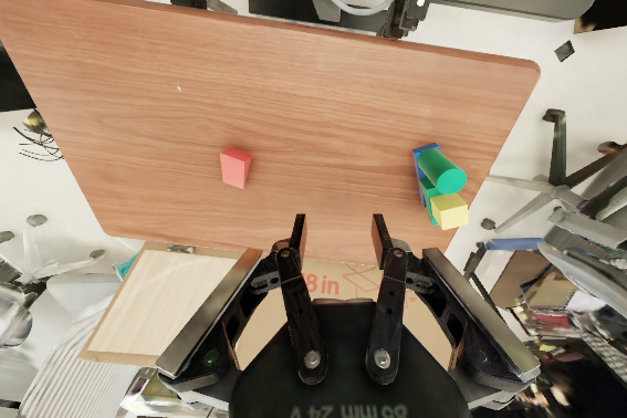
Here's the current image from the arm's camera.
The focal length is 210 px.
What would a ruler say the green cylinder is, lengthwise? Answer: around 6.3 cm
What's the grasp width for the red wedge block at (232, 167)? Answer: around 3.4 cm
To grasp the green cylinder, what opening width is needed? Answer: around 2.8 cm
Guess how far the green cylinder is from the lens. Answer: around 23.0 cm
